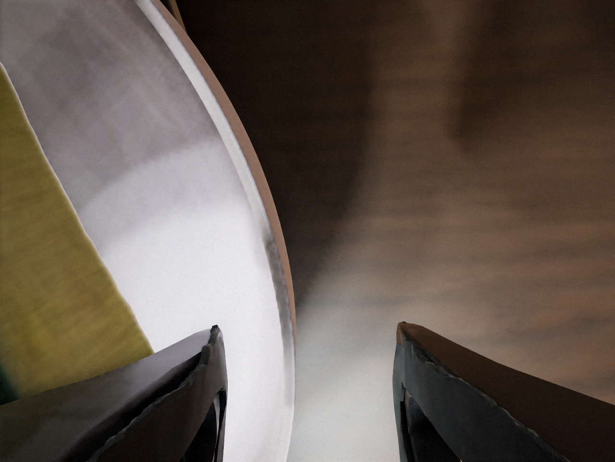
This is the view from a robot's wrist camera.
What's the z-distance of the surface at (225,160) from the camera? approximately 11.4 cm
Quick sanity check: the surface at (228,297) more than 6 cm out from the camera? yes
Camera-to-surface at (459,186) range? approximately 13.6 cm
